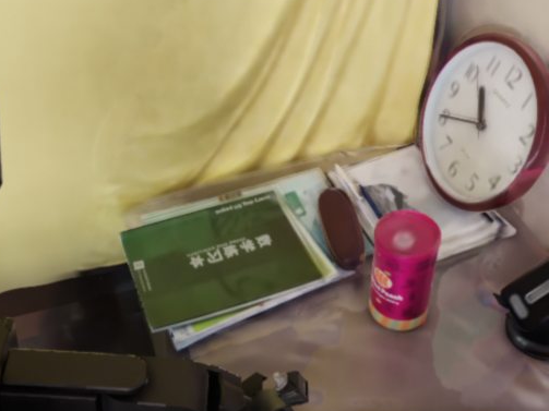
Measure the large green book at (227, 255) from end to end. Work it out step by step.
Real span ≈ 25.7 cm
Edges: (135, 283), (300, 234)
Apparent span = √((300 - 135)² + (283 - 234)²) = 172 px
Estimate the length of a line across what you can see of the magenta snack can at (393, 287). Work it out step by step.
Real span ≈ 7.7 cm
Edges: (371, 284), (430, 293)
Apparent span = √((430 - 371)² + (293 - 284)²) = 60 px
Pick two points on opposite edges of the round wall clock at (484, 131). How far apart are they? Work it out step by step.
Real span ≈ 26.0 cm
Edges: (484, 34), (484, 212)
Apparent span = 212 - 34 = 178 px
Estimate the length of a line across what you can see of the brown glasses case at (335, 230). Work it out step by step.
Real span ≈ 5.8 cm
Edges: (323, 234), (359, 223)
Apparent span = √((359 - 323)² + (234 - 223)²) = 38 px
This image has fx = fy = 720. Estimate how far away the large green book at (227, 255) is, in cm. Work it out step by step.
Distance = focal length · real span / apparent span = 720 · 25.7 / 172 = 107.6 cm
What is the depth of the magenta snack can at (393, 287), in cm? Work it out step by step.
Distance = focal length · real span / apparent span = 720 · 7.7 / 60 = 92.4 cm
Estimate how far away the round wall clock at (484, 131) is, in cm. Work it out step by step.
Distance = focal length · real span / apparent span = 720 · 26.0 / 178 = 105.2 cm
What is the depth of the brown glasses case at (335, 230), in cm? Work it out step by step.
Distance = focal length · real span / apparent span = 720 · 5.8 / 38 = 109.9 cm
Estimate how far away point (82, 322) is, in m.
1.633
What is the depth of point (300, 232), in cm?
110.7
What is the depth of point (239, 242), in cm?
109.0
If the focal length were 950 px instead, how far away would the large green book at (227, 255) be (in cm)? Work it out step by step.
Distance = focal length · real span / apparent span = 950 · 25.7 / 172 = 141.9 cm
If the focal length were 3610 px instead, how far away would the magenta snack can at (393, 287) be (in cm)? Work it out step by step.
Distance = focal length · real span / apparent span = 3610 · 7.7 / 60 = 463.3 cm
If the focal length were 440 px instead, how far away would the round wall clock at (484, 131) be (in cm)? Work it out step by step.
Distance = focal length · real span / apparent span = 440 · 26.0 / 178 = 64.3 cm
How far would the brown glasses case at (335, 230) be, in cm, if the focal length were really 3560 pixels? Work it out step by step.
Distance = focal length · real span / apparent span = 3560 · 5.8 / 38 = 543.4 cm
